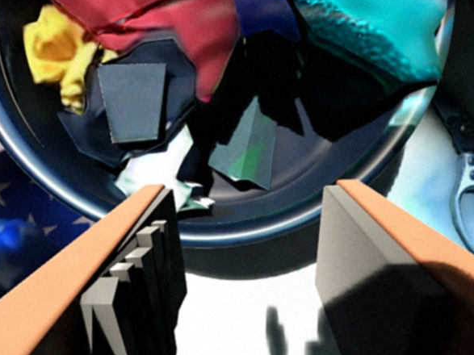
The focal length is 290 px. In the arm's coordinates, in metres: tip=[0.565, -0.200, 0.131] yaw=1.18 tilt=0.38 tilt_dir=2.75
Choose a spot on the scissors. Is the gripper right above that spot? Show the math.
Scissors: pixel (450, 106)
Spot straight below the gripper: (247, 218)
Offset right in the image ~ 0.165 m
Offset up in the image ~ 0.084 m
Image right, in the arm's axes = (cos(yaw), sin(yaw)) = (cos(1.18), sin(1.18)) = (0.381, 0.925)
Image up, in the arm's axes = (-sin(yaw), cos(yaw)) = (-0.925, 0.381)
Move = offset right * image right + offset up * image up = 0.165 * (0.381, 0.925) + 0.084 * (-0.925, 0.381) = (-0.015, 0.185) m
New position = tip + move = (0.565, -0.200) + (-0.015, 0.185) = (0.550, -0.015) m
Distance to move = sqrt((-0.015)**2 + 0.185**2) = 0.186 m
Lined up (within 0.02 m)? 0.186 >= 0.02, so no
